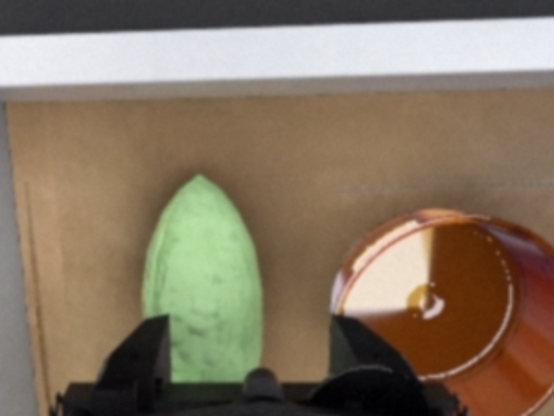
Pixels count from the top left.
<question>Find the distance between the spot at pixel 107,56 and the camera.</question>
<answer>17.9 centimetres</answer>
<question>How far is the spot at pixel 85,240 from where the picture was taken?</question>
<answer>24.9 centimetres</answer>
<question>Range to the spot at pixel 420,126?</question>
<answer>25.0 centimetres</answer>
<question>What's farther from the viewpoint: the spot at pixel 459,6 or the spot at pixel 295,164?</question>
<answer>the spot at pixel 459,6</answer>
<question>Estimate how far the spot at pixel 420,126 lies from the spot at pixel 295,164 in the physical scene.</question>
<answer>4.8 centimetres</answer>
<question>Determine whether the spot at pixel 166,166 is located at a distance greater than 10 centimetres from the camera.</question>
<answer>yep</answer>
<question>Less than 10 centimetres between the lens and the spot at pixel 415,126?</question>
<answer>nope</answer>
